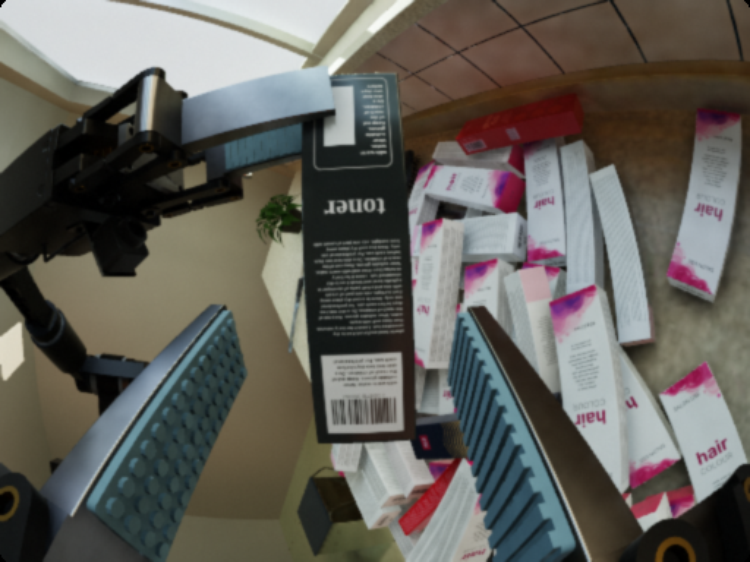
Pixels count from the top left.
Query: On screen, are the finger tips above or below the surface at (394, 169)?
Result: below
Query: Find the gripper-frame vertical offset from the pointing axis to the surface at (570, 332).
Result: down 7.5 centimetres
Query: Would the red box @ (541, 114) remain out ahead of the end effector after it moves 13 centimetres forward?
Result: yes
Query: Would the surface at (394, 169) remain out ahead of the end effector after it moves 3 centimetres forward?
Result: yes
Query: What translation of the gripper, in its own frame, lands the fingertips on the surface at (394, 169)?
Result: right 1.6 centimetres; up 4.2 centimetres; forward 5.3 centimetres
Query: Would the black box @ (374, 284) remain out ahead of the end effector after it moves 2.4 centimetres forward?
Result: yes
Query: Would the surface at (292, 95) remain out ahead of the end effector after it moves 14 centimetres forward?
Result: no
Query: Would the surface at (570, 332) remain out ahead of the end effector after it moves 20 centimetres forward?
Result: no
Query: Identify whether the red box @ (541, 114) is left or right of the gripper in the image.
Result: right
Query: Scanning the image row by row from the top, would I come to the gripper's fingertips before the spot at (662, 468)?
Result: yes
